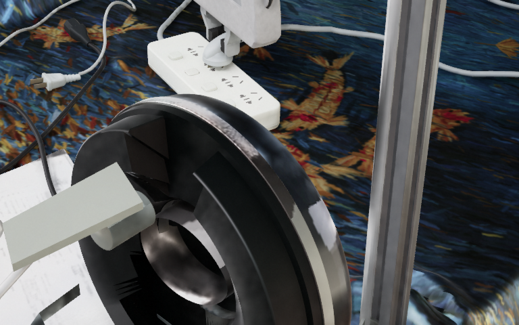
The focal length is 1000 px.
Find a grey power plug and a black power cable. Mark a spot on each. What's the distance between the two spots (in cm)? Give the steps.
Grey power plug: pixel (219, 57), depth: about 117.7 cm
Black power cable: pixel (40, 137), depth: about 109.1 cm
Gap in the image plane: about 21.4 cm
Depth gap = 117.7 - 109.1 = 8.6 cm
Straight-line distance = sqrt(gap in the image plane^2 + depth gap^2) = sqrt(21.4^2 + 8.6^2) = 23.1 cm
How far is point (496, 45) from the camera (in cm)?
130.9
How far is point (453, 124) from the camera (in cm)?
115.2
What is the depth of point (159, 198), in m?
0.728
